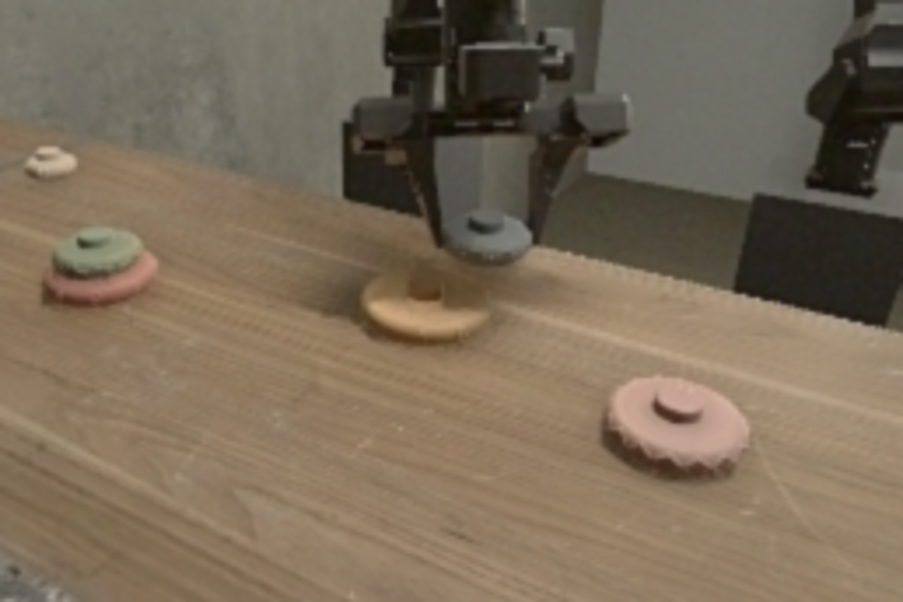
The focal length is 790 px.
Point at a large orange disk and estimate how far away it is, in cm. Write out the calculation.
Location: (383, 309)
Edge pixels: (360, 308), (490, 308)
Size in the image = 490 - 360 = 130 px
Actual size ≈ 9.0 cm
Depth = focal length · actual size / size in the image = 790 · 9.0 / 130 = 54.7 cm
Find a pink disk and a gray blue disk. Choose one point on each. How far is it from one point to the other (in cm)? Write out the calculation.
Pink disk: at (694, 425), depth ≈ 43.1 cm
Gray blue disk: at (505, 250), depth ≈ 52.1 cm
Offset in the image plane ≈ 13.2 cm
Depth offset = 52.1 - 43.1 = 9.0 cm
Total distance = √(offset in the image plane² + depth offset²) = √(13.2² + 9.0²) = 16.0 cm
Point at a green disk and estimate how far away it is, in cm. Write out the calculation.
Location: (106, 260)
Edge pixels: (52, 253), (142, 253)
Size in the image = 142 - 52 = 90 px
Actual size ≈ 6.6 cm
Depth = focal length · actual size / size in the image = 790 · 6.6 / 90 = 57.9 cm
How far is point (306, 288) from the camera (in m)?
0.61
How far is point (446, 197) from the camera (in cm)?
103.0
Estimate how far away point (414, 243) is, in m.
0.69
